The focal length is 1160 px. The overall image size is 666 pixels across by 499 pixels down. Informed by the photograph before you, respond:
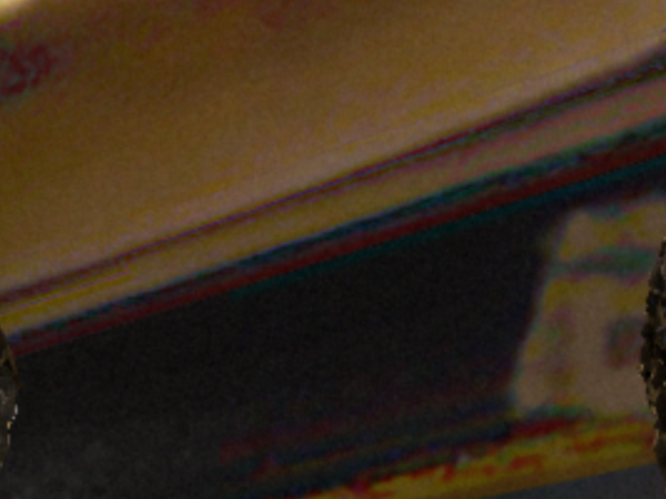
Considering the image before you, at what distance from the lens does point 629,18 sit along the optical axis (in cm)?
42.4

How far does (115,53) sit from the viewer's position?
560mm

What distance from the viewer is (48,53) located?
586 millimetres

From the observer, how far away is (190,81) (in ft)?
1.73

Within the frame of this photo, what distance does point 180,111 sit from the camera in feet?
1.72

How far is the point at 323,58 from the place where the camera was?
49.4 centimetres

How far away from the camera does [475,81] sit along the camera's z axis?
45.0 cm

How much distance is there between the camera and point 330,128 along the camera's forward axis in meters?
0.48

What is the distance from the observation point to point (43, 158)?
1.826ft
